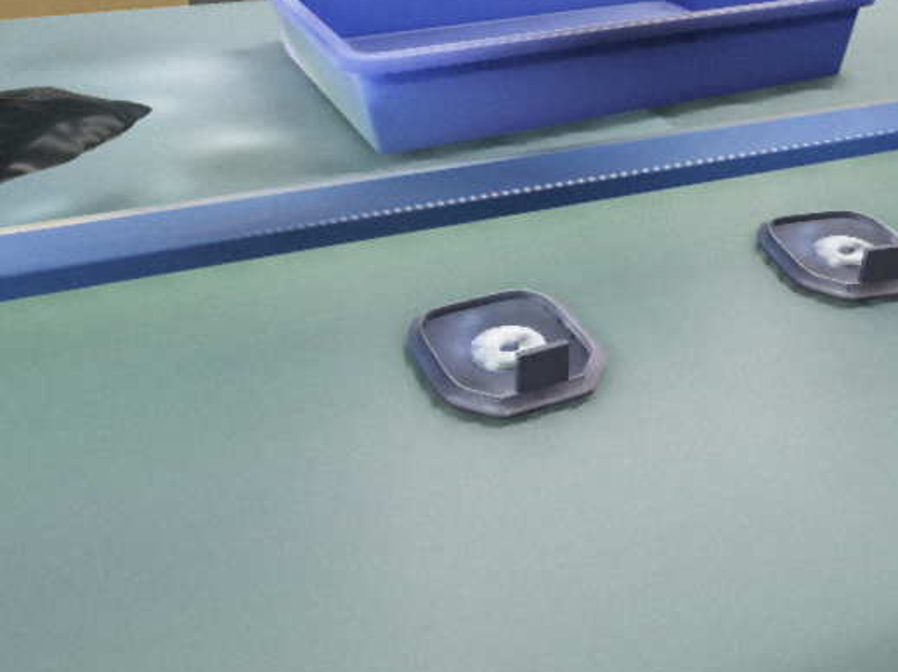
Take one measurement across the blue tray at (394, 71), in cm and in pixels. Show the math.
Real span ≈ 33.4 cm
Opposite edges: (295, 60), (858, 12)
Span in the image = √((858 - 295)² + (60 - 12)²) = 565 px
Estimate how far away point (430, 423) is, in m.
0.322
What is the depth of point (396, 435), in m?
0.316
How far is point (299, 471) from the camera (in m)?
0.300
